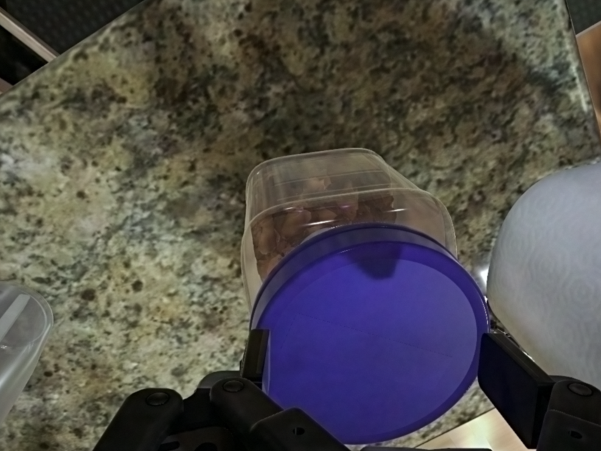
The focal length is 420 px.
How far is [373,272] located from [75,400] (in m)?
0.354

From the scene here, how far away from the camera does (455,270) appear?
0.591ft

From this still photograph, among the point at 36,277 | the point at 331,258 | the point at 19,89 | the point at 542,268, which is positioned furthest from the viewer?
the point at 36,277

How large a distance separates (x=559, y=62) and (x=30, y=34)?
3.386 ft

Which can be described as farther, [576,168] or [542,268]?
[576,168]

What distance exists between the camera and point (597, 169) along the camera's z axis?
1.158 feet

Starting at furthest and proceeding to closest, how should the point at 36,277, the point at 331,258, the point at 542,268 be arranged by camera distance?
the point at 36,277 > the point at 542,268 > the point at 331,258

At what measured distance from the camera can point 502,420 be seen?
584 mm

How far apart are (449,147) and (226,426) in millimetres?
297

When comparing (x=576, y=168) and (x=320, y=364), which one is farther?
(x=576, y=168)

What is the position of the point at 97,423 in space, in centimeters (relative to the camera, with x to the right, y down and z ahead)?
(-19.6, 19.2, 40.5)

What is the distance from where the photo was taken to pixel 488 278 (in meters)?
0.386

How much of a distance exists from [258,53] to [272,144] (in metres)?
0.066

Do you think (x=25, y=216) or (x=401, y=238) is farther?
(x=25, y=216)

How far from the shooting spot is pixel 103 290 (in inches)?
13.98

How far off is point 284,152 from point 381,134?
0.078 metres

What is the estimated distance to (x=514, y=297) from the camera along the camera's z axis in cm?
34.5

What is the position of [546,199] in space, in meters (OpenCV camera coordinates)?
(0.204, -0.022, 0.346)

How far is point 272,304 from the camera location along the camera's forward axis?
0.581 ft

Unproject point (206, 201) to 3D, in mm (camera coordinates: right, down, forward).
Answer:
(-75, -19, 337)

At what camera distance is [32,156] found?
311 mm

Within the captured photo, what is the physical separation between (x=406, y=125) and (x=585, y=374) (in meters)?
0.213

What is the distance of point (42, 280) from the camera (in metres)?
0.346
